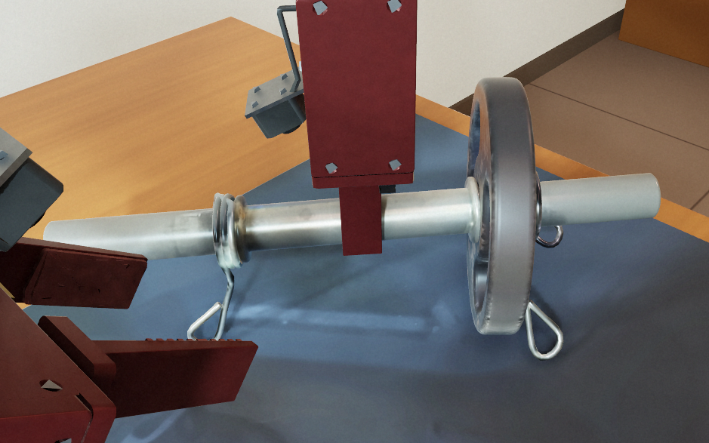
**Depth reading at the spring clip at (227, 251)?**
About 40.1 cm.

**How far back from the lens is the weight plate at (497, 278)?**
About 35.7 cm.

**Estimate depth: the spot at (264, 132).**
About 36.9 cm.

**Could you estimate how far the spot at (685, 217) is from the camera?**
About 52.8 cm.

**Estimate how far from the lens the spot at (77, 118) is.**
About 67.9 cm.

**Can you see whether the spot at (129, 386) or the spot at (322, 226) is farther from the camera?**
The spot at (322, 226).

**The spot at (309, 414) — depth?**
About 39.9 cm.

